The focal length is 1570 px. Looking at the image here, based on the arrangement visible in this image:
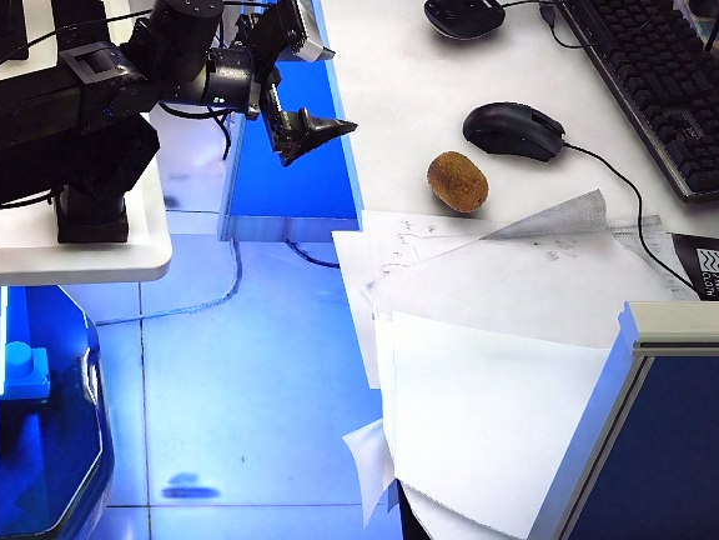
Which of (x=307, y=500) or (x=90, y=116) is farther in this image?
(x=307, y=500)

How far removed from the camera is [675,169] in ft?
5.748

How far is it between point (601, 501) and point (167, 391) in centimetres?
136.9

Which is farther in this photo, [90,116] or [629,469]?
[90,116]

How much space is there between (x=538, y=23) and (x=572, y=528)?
971 millimetres

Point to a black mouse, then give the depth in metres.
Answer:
[536, 134], 1.752 metres

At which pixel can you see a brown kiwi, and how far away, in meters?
(473, 186), 1.650 meters

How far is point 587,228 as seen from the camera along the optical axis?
168.8 cm

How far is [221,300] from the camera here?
253.1 centimetres

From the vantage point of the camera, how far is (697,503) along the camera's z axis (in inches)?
44.17

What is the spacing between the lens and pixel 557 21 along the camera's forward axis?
1.960m

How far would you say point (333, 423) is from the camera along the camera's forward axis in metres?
2.405

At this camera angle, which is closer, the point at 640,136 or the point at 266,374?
the point at 640,136

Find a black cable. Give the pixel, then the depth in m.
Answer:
(546, 9), 1.960 m

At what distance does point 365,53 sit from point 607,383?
898 millimetres

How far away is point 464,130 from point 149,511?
2.629 ft

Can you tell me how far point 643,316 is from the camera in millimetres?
978

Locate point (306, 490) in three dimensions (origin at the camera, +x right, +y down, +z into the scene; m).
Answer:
(-0.078, 0.325, 2.309)

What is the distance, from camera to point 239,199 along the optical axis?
8.410ft

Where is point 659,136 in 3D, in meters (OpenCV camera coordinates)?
(0.343, -0.152, 1.783)
